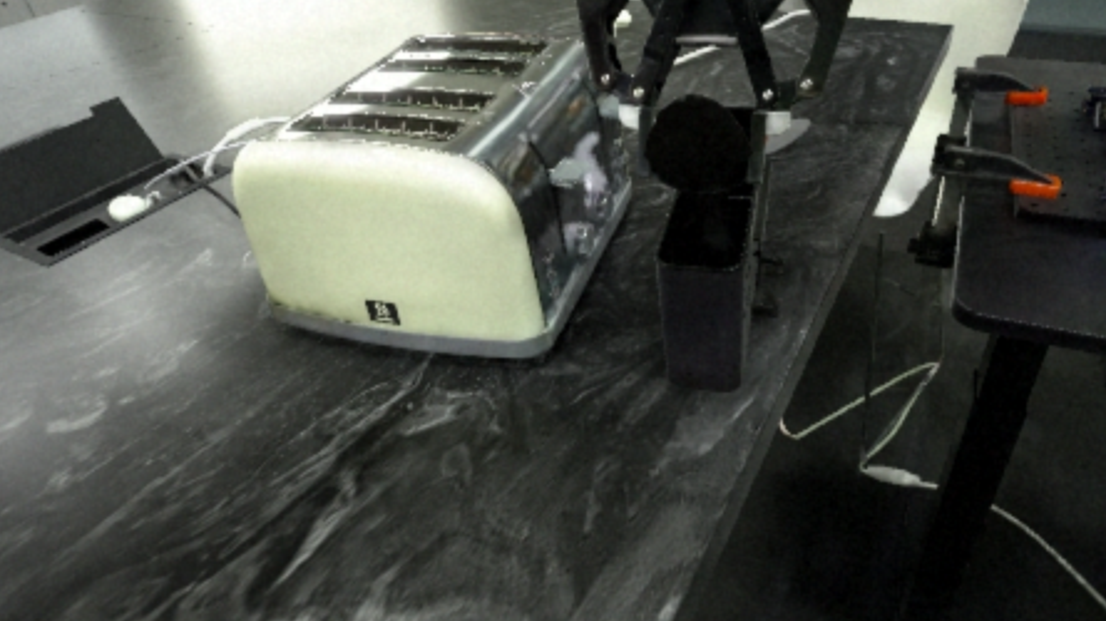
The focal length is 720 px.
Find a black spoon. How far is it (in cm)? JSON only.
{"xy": [702, 145], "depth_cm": 36.0}
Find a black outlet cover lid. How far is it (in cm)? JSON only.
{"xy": [125, 145], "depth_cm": 89.6}
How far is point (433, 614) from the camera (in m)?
0.406
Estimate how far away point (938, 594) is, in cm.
113.7
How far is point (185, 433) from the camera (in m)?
0.532
